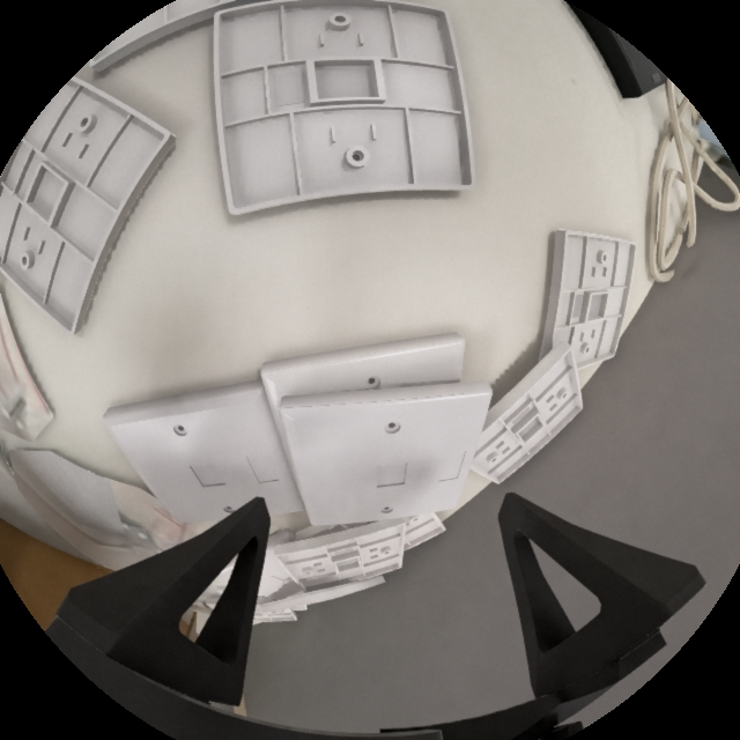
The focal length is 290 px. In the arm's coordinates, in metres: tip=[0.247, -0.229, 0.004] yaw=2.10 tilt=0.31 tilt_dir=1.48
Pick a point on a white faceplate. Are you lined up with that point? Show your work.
White faceplate: pixel (368, 479)
Spot straight below the gripper: (366, 455)
Offset right in the image ≈ 0.001 m
Offset up in the image ≈ -0.017 m
Image right, in the arm's axes = (cos(yaw), sin(yaw)) = (cos(2.10), sin(2.10)) = (-0.505, 0.863)
Image up, in the arm's axes = (-sin(yaw), cos(yaw)) = (-0.863, -0.505)
Move = offset right · image right + offset up · image up = 0.001 · (-0.505, 0.863) + (-0.017) · (-0.863, -0.505) = (0.014, 0.009) m
Target = tip + move = (0.247, -0.229) + (0.014, 0.009) = (0.261, -0.220) m
Distance to move = √(0.014² + 0.009²) = 0.017 m
Lined up (within 0.02 m)? 0.017 < 0.02, so yes
